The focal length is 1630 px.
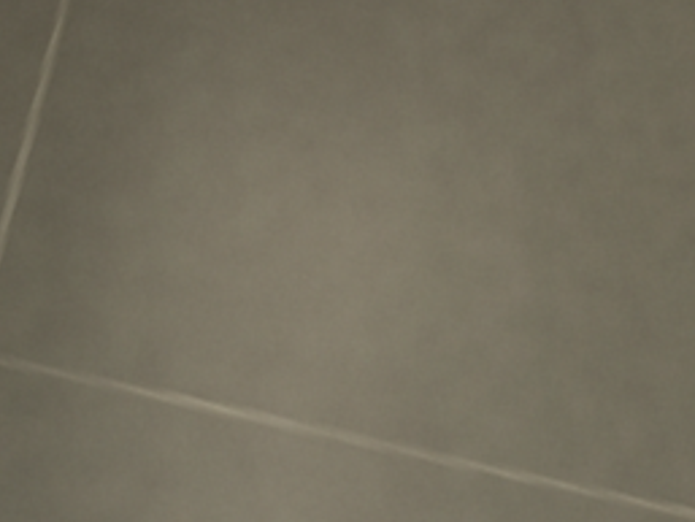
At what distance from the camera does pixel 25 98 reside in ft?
2.702

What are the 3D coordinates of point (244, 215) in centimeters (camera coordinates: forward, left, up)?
(82.1, 5.2, 2.3)

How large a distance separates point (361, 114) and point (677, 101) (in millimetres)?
181

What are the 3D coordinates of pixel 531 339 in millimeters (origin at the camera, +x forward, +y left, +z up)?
(824, -93, -40)

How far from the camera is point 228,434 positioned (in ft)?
2.512

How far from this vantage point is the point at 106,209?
0.805 meters

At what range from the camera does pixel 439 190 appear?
852 mm

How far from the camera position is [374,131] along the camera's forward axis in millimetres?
860

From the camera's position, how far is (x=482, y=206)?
853mm

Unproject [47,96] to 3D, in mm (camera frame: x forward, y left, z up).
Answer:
(827, 153, 84)

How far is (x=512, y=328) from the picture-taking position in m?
0.825

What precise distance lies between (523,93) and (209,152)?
0.179 m

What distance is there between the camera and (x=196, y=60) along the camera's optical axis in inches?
33.69

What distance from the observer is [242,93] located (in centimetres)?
85.3
